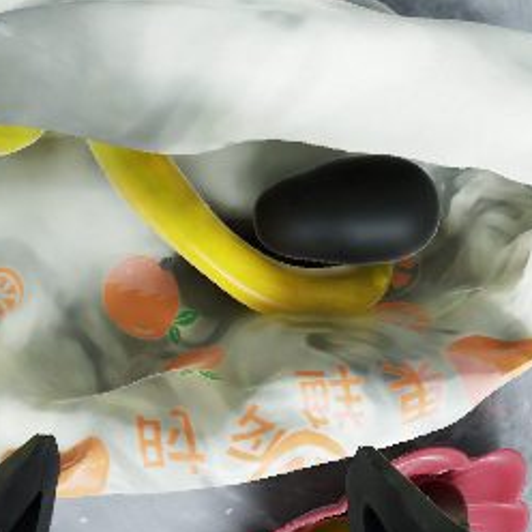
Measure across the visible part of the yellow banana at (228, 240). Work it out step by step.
Real size ≈ 13.7 cm
Edges: (113, 185), (370, 308)
Size in pixels = √((370 - 113)² + (308 - 185)²) = 285 px
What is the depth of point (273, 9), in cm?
8.5
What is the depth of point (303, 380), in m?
0.137
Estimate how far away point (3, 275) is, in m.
0.193
